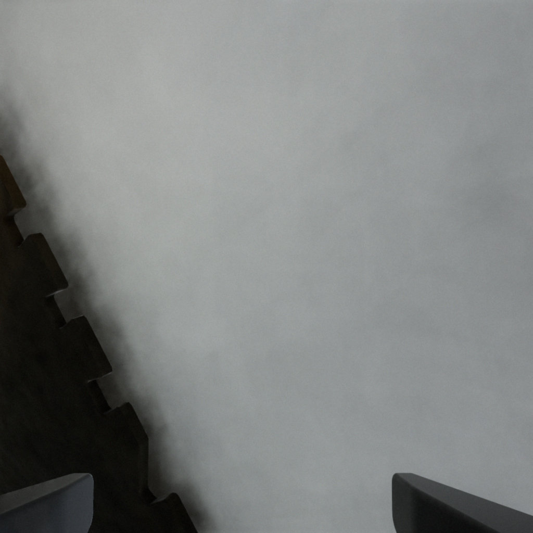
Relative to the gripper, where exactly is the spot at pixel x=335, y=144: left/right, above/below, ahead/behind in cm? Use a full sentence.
The three-part move needed to put the fingertips on the spot at pixel x=335, y=144 is 3.1 cm to the right, 9.9 cm up and 6.5 cm forward.

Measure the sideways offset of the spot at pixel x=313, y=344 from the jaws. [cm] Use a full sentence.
With respect to the gripper tips, the lateral displacement of the spot at pixel x=313, y=344 is 2.5 cm to the right.

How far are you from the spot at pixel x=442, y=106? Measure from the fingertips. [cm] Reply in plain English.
Distance from the fingertips to the spot at pixel x=442, y=106: 12.6 cm.

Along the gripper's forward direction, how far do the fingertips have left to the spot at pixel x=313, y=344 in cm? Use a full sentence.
Ignoring sideways offset, the spot at pixel x=313, y=344 is ahead of the fingertips along the tool axis by 9.4 cm.

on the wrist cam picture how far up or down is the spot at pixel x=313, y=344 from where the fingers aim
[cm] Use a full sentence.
Viewed through the wrist-mounted camera, the spot at pixel x=313, y=344 is displaced vertically from the gripper's boresight by 2.2 cm up.

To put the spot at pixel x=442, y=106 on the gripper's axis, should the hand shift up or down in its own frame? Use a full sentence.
For pointing at the spot at pixel x=442, y=106, the required vertical shift in the gripper's frame is up.

